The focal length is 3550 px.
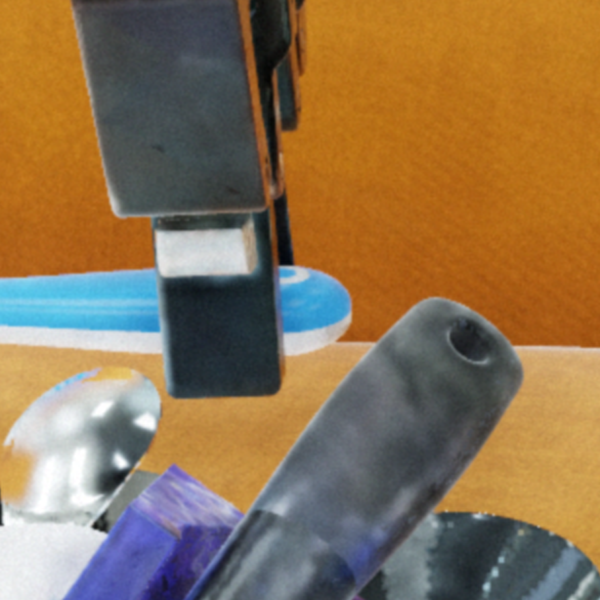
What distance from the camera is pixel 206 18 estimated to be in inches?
22.87

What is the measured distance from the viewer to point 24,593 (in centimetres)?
58.0

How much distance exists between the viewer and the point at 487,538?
0.624 m

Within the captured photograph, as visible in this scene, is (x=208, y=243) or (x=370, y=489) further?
(x=208, y=243)

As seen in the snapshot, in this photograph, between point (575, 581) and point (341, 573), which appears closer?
point (341, 573)

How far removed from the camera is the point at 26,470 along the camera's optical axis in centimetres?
60.9

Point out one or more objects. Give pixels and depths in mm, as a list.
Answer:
- fork [69,301]: 663 mm

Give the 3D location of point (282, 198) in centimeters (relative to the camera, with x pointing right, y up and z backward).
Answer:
(-0.3, 1.9, -67.1)

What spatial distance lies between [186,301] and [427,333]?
7.8 centimetres

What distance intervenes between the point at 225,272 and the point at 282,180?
20 mm

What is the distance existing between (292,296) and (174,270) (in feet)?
0.101

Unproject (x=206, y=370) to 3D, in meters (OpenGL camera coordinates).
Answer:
(-0.017, -0.013, -0.652)

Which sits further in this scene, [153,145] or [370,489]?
[153,145]

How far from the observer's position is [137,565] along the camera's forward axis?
51.8 cm

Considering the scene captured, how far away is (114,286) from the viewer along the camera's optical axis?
0.664 meters

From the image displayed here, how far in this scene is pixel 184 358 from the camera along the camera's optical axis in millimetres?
652

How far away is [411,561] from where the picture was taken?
622mm

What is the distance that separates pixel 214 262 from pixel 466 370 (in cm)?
7.1
